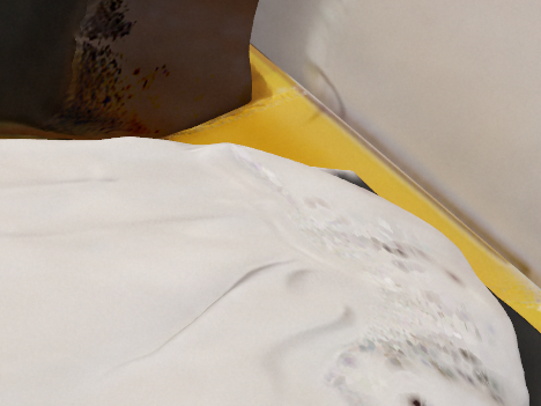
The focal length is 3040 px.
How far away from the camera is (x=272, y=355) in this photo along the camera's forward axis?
1.10 metres

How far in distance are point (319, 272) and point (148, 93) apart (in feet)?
1.10

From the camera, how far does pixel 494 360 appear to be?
1137mm

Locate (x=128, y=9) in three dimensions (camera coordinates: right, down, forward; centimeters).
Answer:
(-6.6, -9.0, 141.0)

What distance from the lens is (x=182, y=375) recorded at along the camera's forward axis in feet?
3.58

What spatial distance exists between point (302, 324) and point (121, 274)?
0.07m

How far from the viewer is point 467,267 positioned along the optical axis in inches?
46.37

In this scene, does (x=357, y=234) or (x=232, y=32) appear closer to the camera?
(x=357, y=234)

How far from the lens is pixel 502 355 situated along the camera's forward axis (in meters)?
1.14

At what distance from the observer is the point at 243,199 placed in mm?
1160

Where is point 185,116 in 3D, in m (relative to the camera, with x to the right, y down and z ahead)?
(-0.042, -0.042, 1.483)

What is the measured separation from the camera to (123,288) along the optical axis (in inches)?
44.18

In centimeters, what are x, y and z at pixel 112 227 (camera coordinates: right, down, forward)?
(-5.9, 0.9, 114.1)

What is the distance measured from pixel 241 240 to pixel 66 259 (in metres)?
0.07

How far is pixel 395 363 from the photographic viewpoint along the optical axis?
43.72 inches

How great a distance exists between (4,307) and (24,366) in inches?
1.15

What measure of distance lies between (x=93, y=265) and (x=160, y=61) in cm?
33.3

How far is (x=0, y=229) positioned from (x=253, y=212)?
98 millimetres

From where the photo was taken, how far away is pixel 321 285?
113.3cm

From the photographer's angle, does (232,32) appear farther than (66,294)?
Yes
